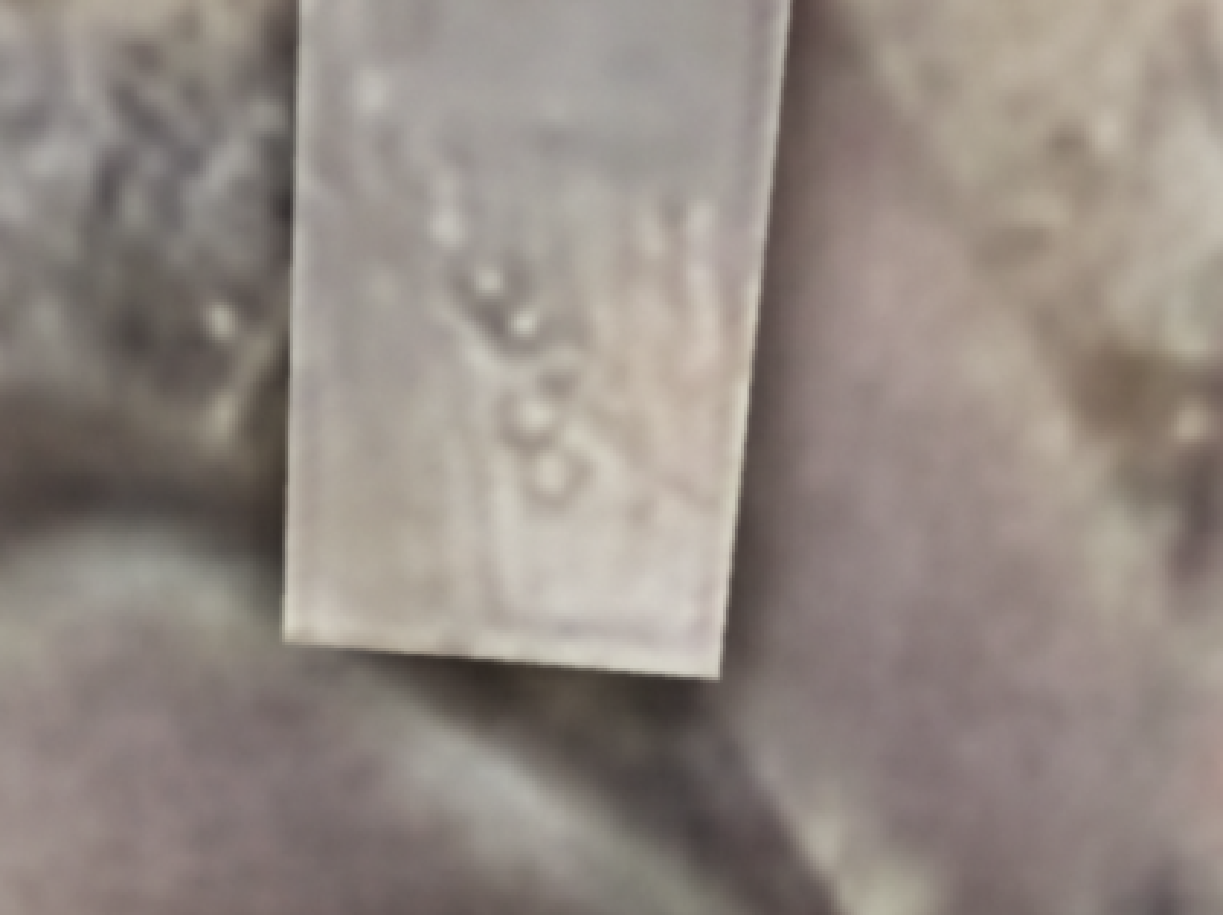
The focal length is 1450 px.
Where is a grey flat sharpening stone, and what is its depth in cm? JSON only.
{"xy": [599, 50], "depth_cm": 14.1}
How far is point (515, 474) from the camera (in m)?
0.149
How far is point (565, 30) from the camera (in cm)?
14.1
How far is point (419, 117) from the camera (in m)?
0.142
